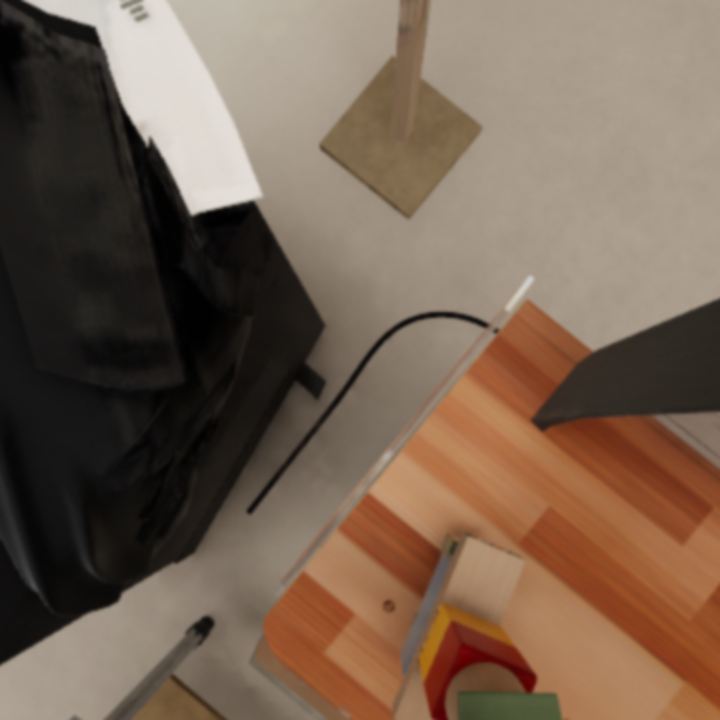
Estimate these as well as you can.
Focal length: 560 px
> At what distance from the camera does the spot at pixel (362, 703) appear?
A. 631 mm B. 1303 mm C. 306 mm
C
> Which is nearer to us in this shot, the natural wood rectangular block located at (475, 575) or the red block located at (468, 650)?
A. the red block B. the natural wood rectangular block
A
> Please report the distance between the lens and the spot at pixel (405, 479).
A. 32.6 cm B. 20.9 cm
A
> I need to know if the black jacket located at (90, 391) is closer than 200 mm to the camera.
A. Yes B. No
B
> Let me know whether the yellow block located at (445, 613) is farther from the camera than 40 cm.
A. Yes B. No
B
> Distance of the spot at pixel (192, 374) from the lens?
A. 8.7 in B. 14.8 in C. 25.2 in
B
